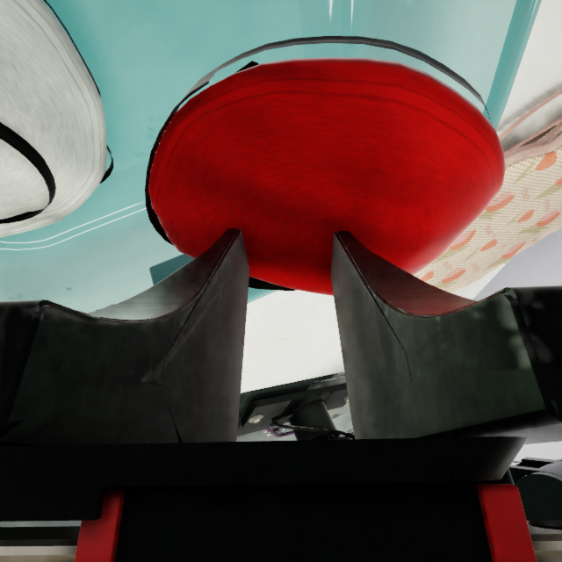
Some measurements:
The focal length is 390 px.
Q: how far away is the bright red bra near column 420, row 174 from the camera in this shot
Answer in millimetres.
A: 106
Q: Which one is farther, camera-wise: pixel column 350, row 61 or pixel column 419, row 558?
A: pixel column 350, row 61
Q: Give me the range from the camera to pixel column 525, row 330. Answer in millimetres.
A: 29
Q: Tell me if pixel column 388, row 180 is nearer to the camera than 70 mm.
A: no
